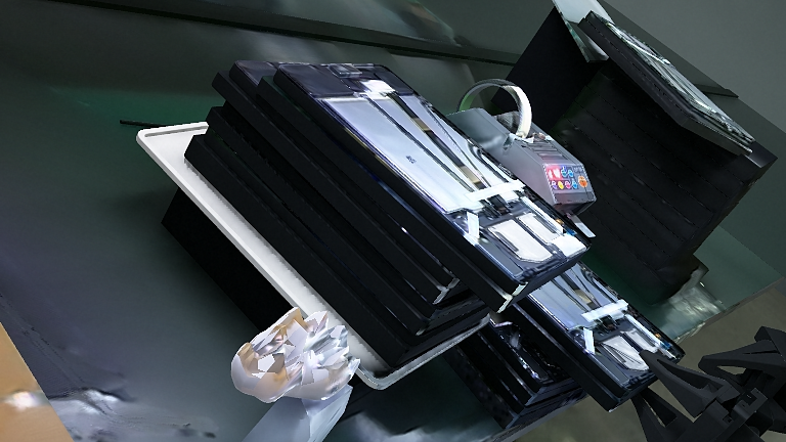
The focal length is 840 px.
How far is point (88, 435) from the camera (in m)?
0.52
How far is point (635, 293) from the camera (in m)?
1.15
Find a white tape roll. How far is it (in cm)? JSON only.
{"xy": [523, 125], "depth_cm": 100.6}
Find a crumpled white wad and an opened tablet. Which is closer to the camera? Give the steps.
Crumpled white wad: at (291, 356), depth ≈ 51.3 cm
Opened tablet: at (483, 209), depth ≈ 61.2 cm
Compare the depths: 51.3 < 61.2
Closer: crumpled white wad
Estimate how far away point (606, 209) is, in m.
1.19
